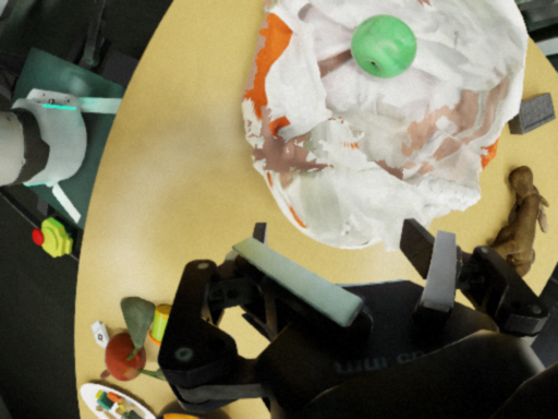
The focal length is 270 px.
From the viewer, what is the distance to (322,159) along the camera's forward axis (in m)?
0.210

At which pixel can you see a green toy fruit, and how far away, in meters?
(371, 47), 0.230 meters

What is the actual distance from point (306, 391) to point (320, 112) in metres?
0.255

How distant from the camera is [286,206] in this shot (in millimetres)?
243

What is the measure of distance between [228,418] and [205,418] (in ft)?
0.185

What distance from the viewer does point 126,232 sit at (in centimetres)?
34.7

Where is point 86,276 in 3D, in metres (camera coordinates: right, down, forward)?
(-0.329, 0.114, 0.366)

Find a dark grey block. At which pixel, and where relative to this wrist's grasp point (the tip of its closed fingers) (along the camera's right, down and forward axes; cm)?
[535,106], offset (38.7, -18.1, 10.1)

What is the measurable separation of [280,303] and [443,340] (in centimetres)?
5.8

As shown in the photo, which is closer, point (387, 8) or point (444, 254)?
point (444, 254)

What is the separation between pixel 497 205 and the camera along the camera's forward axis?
0.343 meters

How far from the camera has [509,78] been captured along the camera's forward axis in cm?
18.2

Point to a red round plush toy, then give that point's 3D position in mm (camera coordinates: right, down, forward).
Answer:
(137,323), at (-223, 180, 356)

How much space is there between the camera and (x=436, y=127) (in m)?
0.311

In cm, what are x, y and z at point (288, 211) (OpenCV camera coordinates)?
(0.8, 0.1, 24.4)

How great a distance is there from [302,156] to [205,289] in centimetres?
15.9

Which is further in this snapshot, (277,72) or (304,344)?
(277,72)

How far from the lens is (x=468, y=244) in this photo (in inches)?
14.11

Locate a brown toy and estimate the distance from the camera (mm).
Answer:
(513, 237), 311 mm

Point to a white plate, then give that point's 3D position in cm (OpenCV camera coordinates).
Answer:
(87, 395), at (-48.2, 46.8, 43.5)

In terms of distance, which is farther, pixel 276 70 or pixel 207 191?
pixel 207 191

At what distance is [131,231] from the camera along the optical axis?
34.7 centimetres
